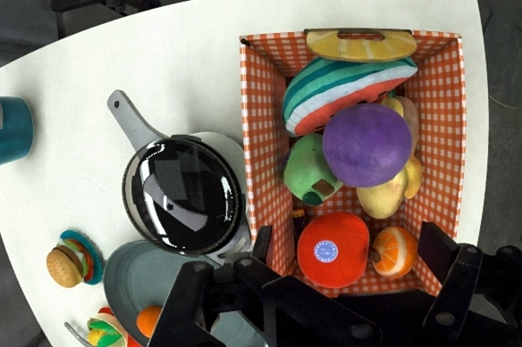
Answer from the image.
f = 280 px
1. So if I just push forward from here, do I pass within 0.03 m of the purple round toy near column 357, row 132? Answer yes or no.
No.
2. So if I just push forward from here, do I pass within 0.05 m of the halved orange toy near column 391, row 251? Answer yes or no.
No.
3. So if I just push forward from here, do I pass within 0.03 m of the red tomato near column 342, row 260? Answer yes or no.
No.
4. What is the two-direction offset between the gripper axis and the toy burger top bun? Reply in plain English.
The sideways and vertical offset from the gripper's axis to the toy burger top bun is 0.355 m left and 0.164 m down.
5. How far to the side of the end effector does the spot at column 377, row 48 lie? Reply in plain English.
The side offset from the fingertips to the spot at column 377, row 48 works out to 0.024 m right.
